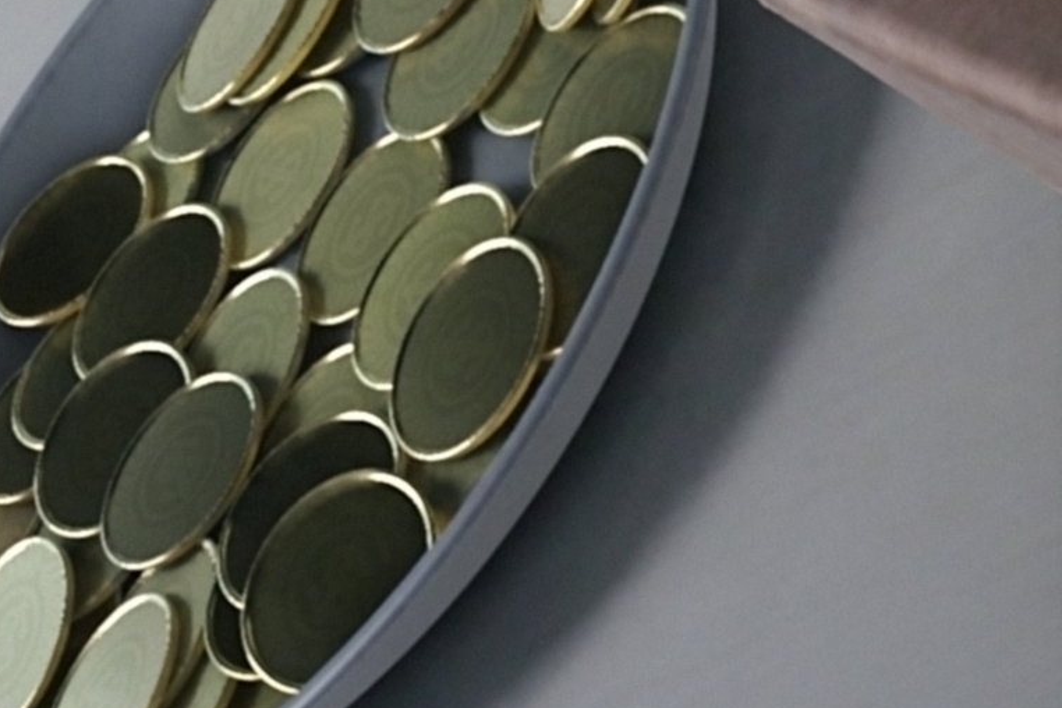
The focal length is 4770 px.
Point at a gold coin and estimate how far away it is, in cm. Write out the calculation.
Pixel: (488, 290)
Opposite edges: (417, 456), (525, 241)
Size in the image = √((525 − 417)² + (456 − 241)²) = 241 px
Real size ≈ 3.3 cm
Distance = focal length × real size ÷ size in the image = 4770 × 3.3 ÷ 241 = 65.3 cm
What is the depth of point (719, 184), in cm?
65.0
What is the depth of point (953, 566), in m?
0.567
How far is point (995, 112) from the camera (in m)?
0.423
